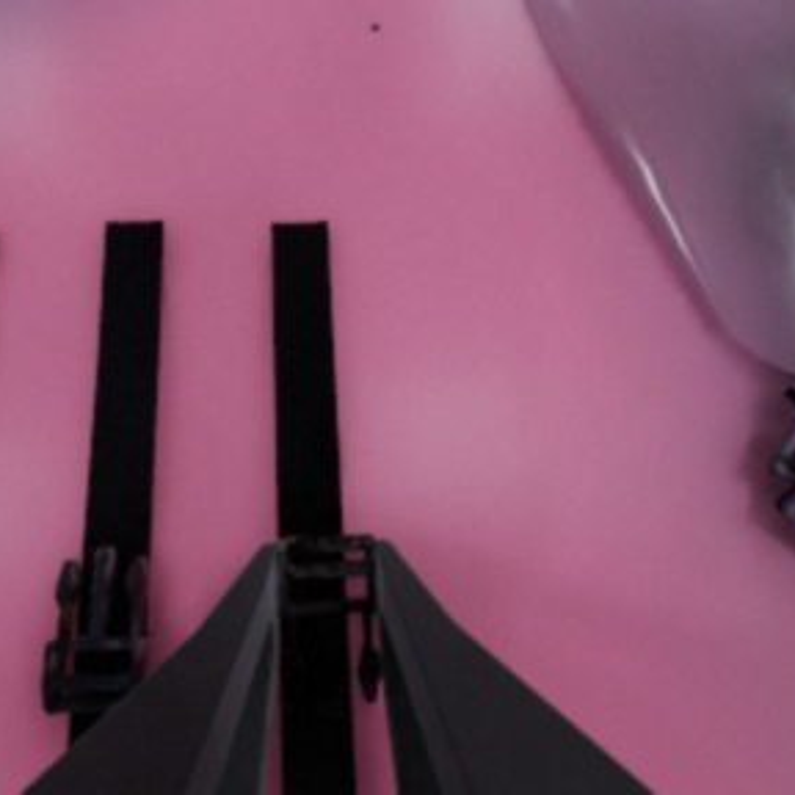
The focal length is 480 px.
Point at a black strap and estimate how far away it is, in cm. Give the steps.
Location: (305, 252)
Edge pixels: (273, 380), (336, 379)
Size in the image = sqrt((336 - 273)^2 + (380 - 379)^2) = 63 px
Real size: about 1.7 cm
Depth = focal length * real size / size in the image = 480 * 1.7 / 63 = 13.0 cm
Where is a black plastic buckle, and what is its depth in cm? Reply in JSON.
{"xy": [371, 672], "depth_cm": 10.0}
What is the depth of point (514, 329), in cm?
14.1
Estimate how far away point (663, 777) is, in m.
0.11
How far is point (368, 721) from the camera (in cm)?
11.6
